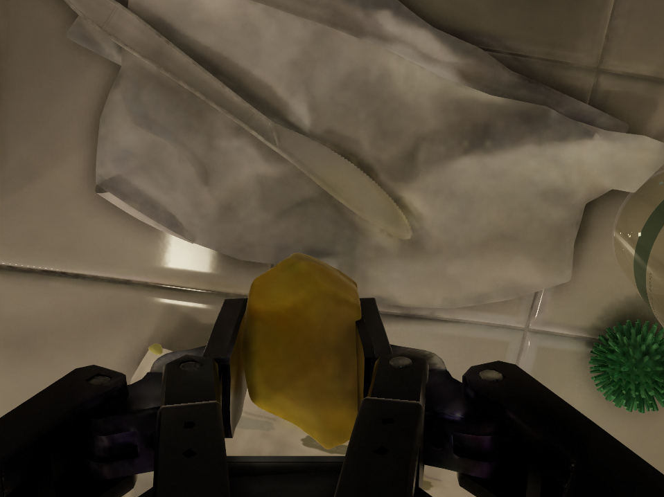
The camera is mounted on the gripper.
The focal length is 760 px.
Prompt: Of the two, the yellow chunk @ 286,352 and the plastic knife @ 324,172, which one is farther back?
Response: The plastic knife

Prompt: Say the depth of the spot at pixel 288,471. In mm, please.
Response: 136 mm

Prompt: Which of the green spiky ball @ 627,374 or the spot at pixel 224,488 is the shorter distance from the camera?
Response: The spot at pixel 224,488

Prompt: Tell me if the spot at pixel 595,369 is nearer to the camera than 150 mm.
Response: No

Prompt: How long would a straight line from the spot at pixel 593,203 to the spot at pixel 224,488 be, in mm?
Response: 231 mm

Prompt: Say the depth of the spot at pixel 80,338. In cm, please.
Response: 30.8 cm

